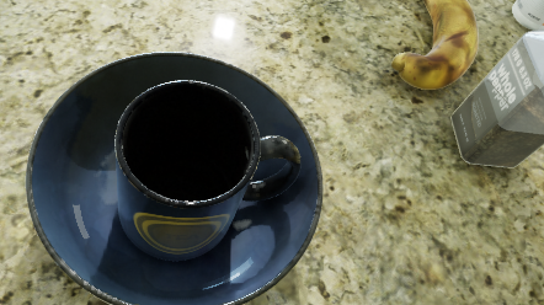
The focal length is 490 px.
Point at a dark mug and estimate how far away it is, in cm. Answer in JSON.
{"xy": [186, 134], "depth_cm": 35.0}
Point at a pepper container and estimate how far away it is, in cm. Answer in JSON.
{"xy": [536, 79], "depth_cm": 34.6}
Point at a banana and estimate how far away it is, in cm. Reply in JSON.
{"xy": [441, 67], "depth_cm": 45.3}
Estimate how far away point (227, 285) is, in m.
0.32
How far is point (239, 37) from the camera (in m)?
0.48
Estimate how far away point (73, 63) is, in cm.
42.4
